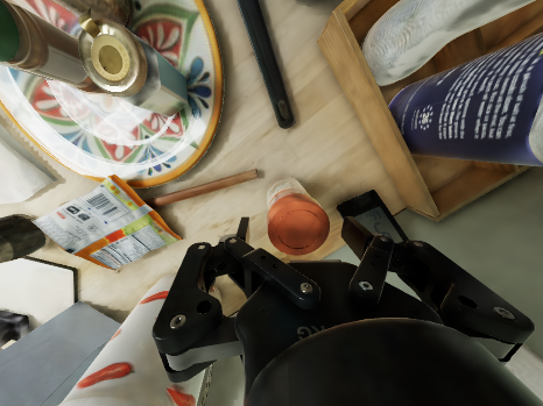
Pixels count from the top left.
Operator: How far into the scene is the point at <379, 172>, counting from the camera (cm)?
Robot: 26.3
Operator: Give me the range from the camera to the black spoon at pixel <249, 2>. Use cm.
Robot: 18.6
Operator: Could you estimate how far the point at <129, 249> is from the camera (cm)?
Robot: 25.7
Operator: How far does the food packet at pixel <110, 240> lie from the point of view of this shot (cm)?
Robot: 24.9
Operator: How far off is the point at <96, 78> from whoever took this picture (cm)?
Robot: 13.9
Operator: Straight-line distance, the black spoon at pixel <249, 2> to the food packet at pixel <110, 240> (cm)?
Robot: 34.4
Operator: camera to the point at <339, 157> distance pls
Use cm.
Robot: 25.4
